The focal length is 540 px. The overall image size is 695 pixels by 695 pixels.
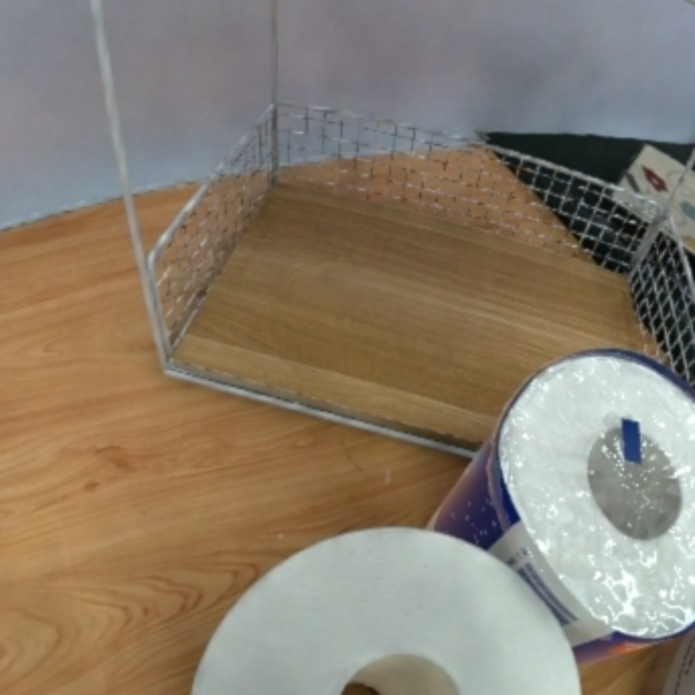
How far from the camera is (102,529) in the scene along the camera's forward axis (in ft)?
0.769

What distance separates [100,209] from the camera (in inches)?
15.55

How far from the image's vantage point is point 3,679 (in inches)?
6.93

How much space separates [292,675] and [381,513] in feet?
0.471

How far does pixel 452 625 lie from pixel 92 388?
0.242 meters

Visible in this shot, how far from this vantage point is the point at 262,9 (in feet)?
1.217

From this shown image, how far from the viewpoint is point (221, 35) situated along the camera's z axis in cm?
37.5

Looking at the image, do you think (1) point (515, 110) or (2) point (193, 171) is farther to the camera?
(1) point (515, 110)

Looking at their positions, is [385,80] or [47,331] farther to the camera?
[385,80]

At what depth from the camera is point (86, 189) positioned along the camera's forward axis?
1.395ft

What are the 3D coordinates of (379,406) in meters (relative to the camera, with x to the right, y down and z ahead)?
(0.018, 0.031, 0.286)

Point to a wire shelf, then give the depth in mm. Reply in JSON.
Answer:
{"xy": [400, 325], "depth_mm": 326}

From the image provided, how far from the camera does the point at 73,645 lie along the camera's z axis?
0.195 m

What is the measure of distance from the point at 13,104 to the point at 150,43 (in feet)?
0.393

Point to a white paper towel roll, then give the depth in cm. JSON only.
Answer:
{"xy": [471, 687], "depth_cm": 12.3}

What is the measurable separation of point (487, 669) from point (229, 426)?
7.59 inches

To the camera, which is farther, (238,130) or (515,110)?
(515,110)

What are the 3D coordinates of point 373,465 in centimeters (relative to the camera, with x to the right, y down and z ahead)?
(1.4, 6.2, 27.8)

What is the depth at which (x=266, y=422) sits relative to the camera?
11.29 inches
